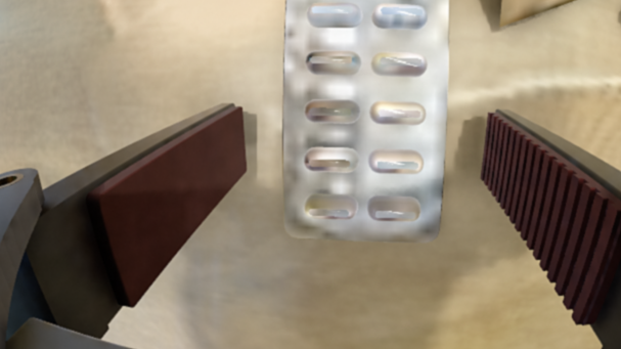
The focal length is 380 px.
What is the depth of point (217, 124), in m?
0.093
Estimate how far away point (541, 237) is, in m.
0.069
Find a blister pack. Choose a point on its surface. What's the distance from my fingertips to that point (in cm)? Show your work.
Where the fingertips would meet: at (364, 134), depth: about 12.1 cm
Blister pack: at (367, 150), depth: about 13.3 cm
Ahead = object depth - fingertip depth = 13.3 - 12.1 = 1.2 cm
Right of the fingertips: about 0.2 cm
Down from the fingertips: about 0.5 cm
Total distance = sqrt(ahead^2 + right^2 + down^2) = sqrt(1.2^2 + 0.2^2 + 0.5^2) = 1.3 cm
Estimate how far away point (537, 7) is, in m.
0.114
